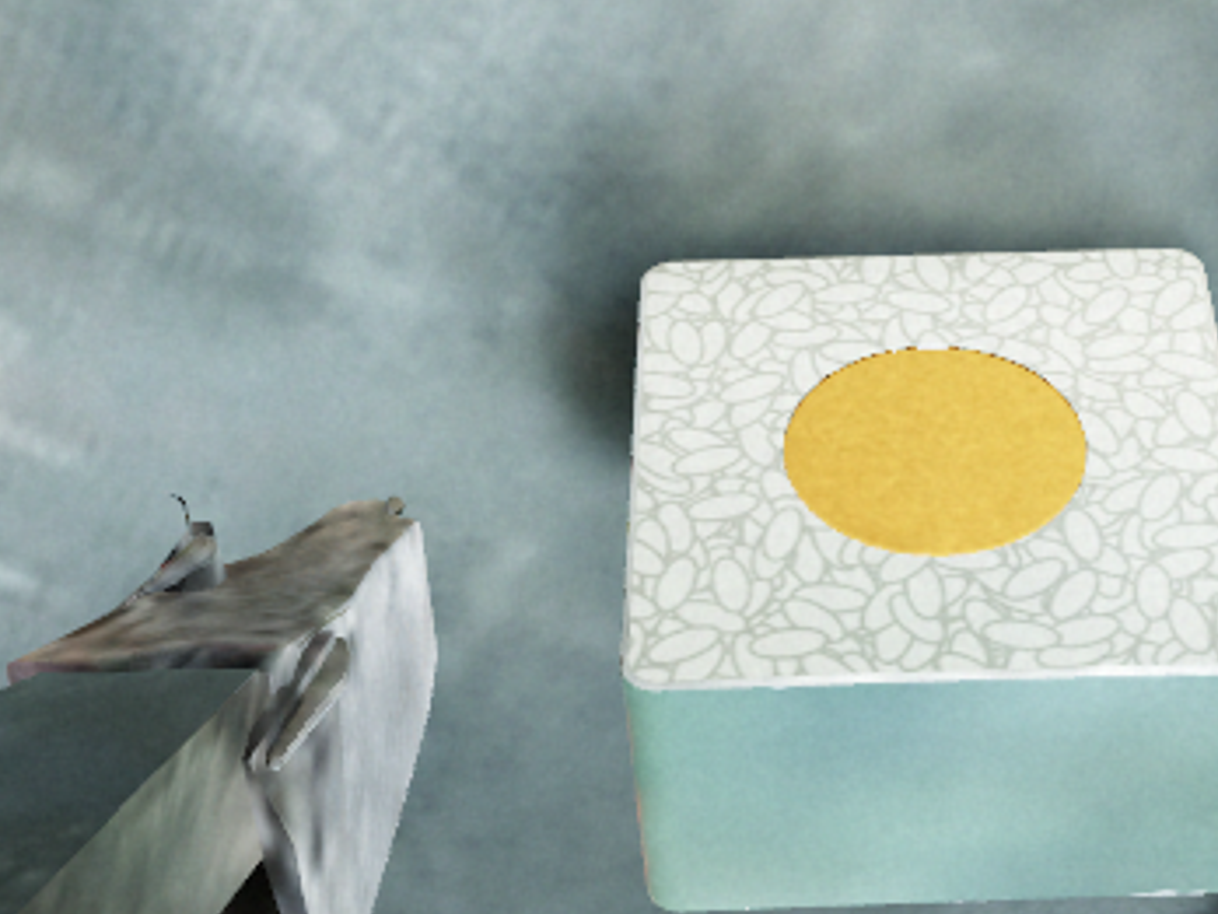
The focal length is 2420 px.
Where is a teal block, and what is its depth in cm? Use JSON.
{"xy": [866, 604], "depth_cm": 13.7}
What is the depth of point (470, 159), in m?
0.153
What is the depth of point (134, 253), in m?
0.157
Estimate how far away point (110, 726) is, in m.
0.109
